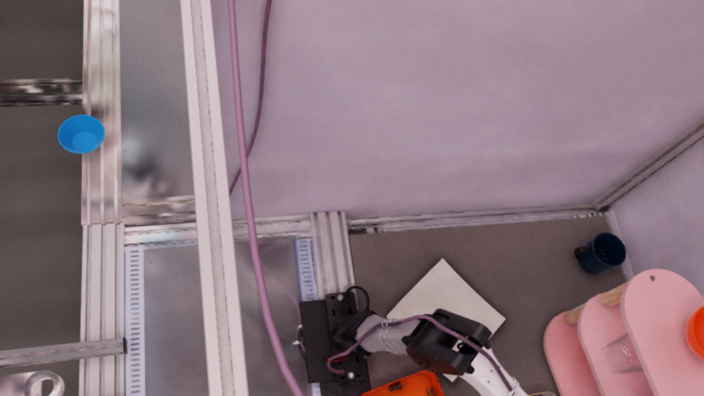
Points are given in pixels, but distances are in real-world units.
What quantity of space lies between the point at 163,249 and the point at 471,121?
753mm

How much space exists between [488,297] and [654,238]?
17.36 inches

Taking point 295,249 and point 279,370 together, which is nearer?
point 279,370

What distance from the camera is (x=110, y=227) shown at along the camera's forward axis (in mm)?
1477

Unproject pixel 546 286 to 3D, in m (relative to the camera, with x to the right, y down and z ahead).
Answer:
(0.486, 0.221, 1.616)

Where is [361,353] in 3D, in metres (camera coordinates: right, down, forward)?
(0.021, 0.322, 1.336)

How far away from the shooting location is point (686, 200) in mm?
1488

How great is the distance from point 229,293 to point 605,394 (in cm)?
106.4

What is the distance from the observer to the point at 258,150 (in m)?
1.245

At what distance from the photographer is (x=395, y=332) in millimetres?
1190

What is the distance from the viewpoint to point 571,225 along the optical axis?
5.577 feet

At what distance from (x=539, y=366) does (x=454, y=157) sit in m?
0.550

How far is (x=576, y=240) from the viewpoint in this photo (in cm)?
168.5

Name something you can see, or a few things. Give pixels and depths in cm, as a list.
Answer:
- dark blue cup (597, 251): 167.3 cm

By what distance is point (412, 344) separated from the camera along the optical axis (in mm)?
1099

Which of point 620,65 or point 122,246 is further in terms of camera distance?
point 122,246

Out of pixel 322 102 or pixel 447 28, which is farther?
pixel 322 102

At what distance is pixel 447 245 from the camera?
63.50 inches
